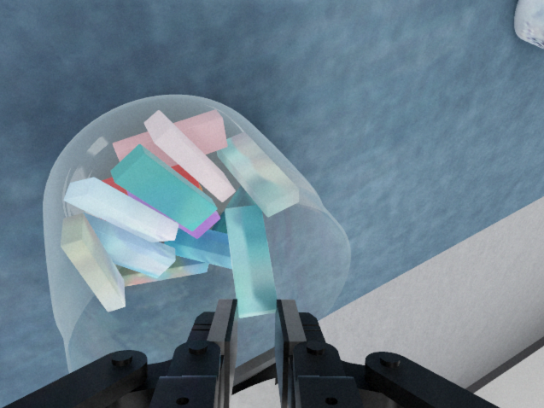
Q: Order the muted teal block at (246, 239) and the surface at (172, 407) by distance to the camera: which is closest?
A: That would be the surface at (172, 407).
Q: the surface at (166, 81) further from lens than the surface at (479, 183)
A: no
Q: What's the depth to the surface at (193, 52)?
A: Maybe 0.154 metres.
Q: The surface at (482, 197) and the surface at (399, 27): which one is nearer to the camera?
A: Closer: the surface at (399, 27)
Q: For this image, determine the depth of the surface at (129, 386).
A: Close to 0.100 metres.
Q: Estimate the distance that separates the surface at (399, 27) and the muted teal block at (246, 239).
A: They're about 0.118 metres apart.
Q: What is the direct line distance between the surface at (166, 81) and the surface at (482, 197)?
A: I'd say 0.275 metres.
